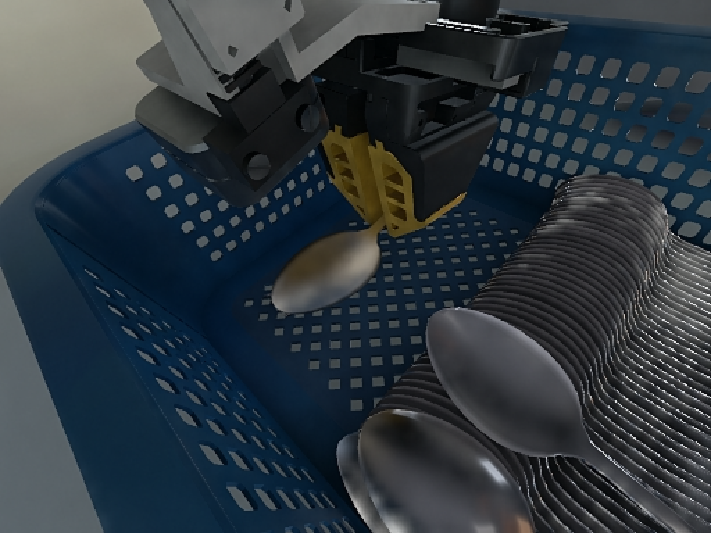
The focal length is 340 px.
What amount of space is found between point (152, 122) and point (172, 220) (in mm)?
116

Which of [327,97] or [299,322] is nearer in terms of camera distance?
[327,97]

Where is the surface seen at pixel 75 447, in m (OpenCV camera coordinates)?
(-0.060, 0.039, 0.073)

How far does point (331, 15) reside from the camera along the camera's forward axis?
8.0 cm

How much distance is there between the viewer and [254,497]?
0.266ft

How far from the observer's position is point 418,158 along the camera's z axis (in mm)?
120

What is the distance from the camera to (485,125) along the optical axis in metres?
0.145

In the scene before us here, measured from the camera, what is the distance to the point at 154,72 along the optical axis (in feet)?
0.291

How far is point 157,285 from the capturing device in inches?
7.37

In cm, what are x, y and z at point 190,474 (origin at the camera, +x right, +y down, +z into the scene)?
(-3.2, 4.1, 6.7)

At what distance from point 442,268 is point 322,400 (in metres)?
0.110

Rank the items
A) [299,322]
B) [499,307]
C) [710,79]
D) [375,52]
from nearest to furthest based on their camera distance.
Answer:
[375,52], [499,307], [299,322], [710,79]

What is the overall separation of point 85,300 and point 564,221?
220 millimetres

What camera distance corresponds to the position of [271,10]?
0.194ft

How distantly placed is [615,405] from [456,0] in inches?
6.27

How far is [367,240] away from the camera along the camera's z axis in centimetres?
17.8

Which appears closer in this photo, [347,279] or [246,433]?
[246,433]

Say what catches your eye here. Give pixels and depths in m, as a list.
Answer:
- tablespoon [683,333]: 0.155 m
- blue basket [122,422]: 0.074 m
